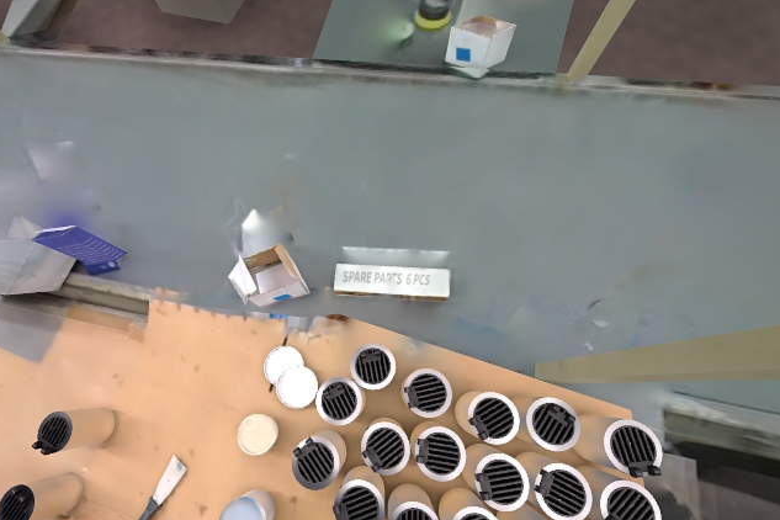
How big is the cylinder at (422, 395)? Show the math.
True size: about 8.7 cm
Endpoints: (407, 406), (447, 379)
Size in the image = sqrt((447 - 407)^2 + (406 - 379)^2) = 48 px
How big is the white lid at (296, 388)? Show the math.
True size: about 8.7 cm
Endpoints: (296, 365), (296, 407)
Size in the image = 407 - 365 = 42 px
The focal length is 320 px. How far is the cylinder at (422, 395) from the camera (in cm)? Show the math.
Depth = focal length * true size / size in the image = 320 * 8.7 / 48 = 58.0 cm
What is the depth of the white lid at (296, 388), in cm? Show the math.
Depth = focal length * true size / size in the image = 320 * 8.7 / 42 = 66.3 cm
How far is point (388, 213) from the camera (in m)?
0.875
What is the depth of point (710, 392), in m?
0.679
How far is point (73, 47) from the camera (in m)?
1.191
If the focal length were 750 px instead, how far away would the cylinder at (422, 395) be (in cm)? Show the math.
Depth = focal length * true size / size in the image = 750 * 8.7 / 48 = 135.9 cm
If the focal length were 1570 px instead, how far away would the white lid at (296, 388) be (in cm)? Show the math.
Depth = focal length * true size / size in the image = 1570 * 8.7 / 42 = 325.2 cm
